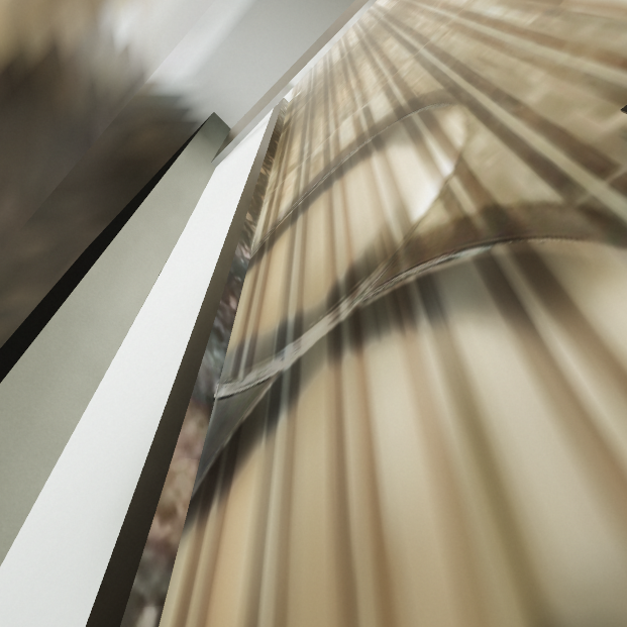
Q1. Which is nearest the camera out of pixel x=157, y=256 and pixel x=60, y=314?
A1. Pixel x=60, y=314.

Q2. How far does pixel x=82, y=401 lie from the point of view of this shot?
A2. 721 mm.

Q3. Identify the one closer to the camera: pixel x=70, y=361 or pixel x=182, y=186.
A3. Pixel x=70, y=361.

